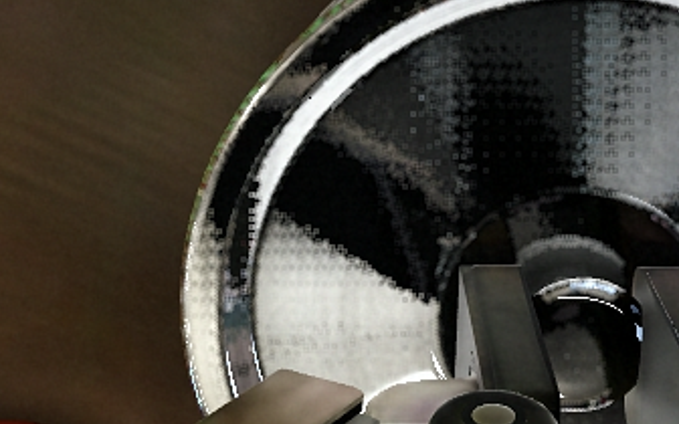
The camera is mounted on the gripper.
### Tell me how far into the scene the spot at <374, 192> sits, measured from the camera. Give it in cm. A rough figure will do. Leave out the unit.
17

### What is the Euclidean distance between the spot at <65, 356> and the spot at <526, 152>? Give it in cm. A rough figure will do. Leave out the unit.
11

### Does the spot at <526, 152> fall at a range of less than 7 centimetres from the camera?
no

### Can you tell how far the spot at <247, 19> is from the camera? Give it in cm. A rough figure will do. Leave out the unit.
22

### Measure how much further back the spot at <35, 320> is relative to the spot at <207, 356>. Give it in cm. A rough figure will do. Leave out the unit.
6

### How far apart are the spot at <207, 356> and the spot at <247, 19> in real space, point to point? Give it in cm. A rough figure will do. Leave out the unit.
7

